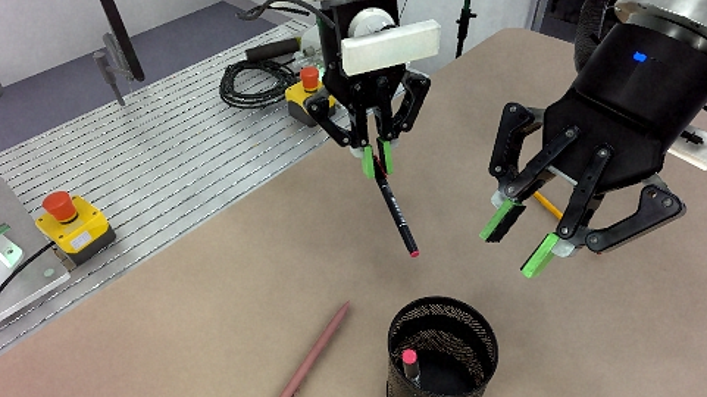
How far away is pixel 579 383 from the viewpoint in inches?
16.36

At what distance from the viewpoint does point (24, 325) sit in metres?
0.630

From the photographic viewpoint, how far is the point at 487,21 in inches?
79.74

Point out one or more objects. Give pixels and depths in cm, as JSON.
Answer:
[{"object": "dark grip", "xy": [296, 46], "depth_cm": 108.3}, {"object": "dusty pink pen", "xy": [335, 324], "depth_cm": 45.7}, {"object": "emergency stop button", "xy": [74, 218], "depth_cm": 68.2}, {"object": "black mesh pen holder", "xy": [450, 393], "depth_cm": 41.2}]

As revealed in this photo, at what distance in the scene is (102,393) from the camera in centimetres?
42.7

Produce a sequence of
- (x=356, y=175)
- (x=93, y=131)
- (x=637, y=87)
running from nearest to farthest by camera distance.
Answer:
(x=637, y=87)
(x=356, y=175)
(x=93, y=131)

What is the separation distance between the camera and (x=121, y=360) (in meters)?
0.449

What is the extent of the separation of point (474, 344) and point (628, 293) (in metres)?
0.206

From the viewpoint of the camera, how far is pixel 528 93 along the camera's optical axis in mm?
741

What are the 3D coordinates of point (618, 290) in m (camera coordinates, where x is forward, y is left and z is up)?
(0.481, -0.278, -0.097)

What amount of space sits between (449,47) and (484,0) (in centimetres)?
30.7

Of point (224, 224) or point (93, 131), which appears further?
point (93, 131)

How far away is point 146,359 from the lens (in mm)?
449

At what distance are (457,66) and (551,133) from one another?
0.516 meters

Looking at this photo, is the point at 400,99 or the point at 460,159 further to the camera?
the point at 400,99

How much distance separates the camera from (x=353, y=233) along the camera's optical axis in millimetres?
551

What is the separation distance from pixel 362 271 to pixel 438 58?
2033mm

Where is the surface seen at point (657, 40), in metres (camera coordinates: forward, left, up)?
(0.269, -0.178, 0.092)
